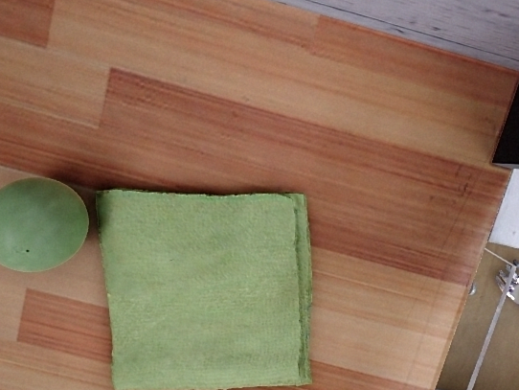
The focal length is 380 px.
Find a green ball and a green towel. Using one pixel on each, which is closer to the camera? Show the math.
Green ball: pixel (51, 237), depth ~ 15.7 cm
Green towel: pixel (190, 318), depth ~ 19.1 cm
Comparison: 15.7 < 19.1
Closer to the camera: green ball
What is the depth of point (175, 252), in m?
0.186
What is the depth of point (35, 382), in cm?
20.4
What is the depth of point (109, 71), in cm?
18.2
